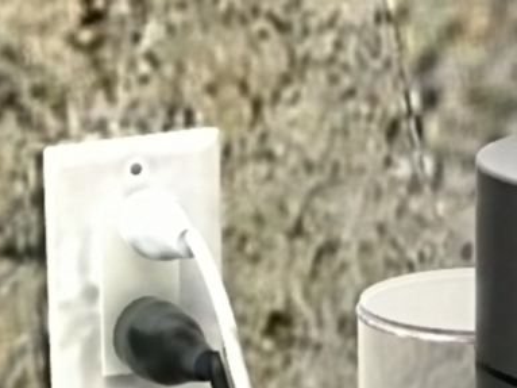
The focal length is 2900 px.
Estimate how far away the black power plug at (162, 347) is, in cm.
113.2
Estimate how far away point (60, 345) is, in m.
1.12
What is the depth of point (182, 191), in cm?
112.3
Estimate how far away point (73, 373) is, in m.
1.13
